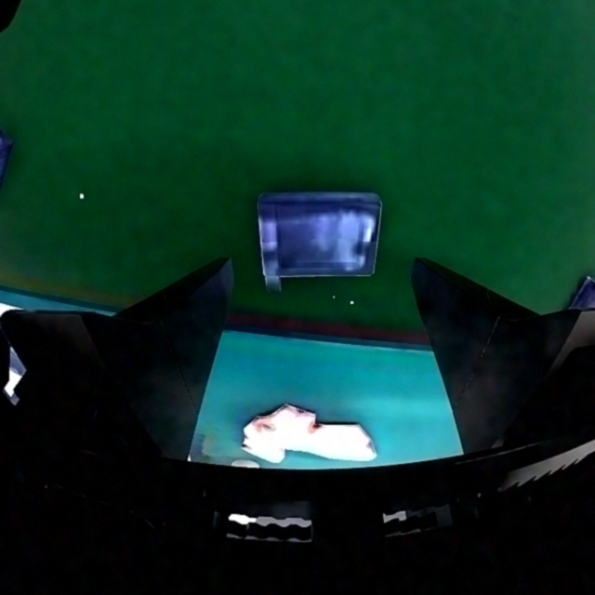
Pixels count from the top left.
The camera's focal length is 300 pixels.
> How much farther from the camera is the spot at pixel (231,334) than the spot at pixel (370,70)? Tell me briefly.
Around 0.069 metres, I think.
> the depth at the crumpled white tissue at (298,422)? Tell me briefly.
Depth: 0.200 metres.
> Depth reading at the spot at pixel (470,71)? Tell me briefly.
Estimated at 0.084 metres.
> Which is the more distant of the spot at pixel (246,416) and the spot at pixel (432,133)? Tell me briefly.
That's the spot at pixel (246,416).
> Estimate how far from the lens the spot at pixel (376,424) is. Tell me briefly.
0.215 metres, roughly.
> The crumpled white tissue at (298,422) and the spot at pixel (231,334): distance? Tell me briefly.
They're about 0.088 metres apart.
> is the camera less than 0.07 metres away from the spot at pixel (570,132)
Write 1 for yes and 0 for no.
0
